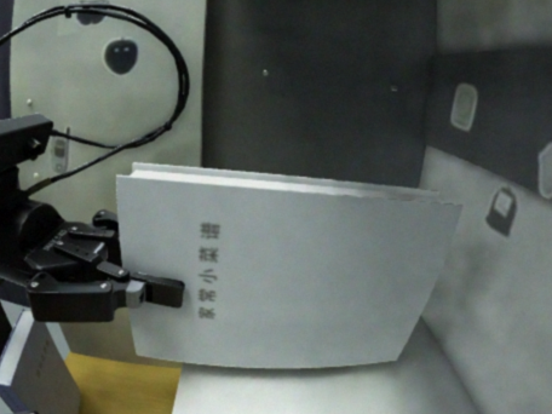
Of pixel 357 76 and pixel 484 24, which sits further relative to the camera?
pixel 357 76

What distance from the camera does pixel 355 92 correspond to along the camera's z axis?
332 mm

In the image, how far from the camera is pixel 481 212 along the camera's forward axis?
0.260 metres

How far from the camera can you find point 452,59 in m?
0.277

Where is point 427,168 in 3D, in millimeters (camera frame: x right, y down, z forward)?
(202, -47, 362)

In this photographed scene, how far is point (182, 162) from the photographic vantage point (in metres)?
0.322

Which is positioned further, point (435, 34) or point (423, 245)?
point (435, 34)

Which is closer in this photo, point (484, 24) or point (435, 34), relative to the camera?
point (484, 24)

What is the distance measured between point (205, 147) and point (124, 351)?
37.2cm

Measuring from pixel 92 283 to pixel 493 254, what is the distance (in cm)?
33.4

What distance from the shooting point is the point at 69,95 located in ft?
0.885

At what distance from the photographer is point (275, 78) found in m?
0.319

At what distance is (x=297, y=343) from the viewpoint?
0.764ft

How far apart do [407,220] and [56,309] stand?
0.242 meters

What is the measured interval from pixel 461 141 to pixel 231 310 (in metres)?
0.283

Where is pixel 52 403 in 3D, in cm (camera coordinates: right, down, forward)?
(-35.2, 33.6, 32.2)

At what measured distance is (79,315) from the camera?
0.156 meters

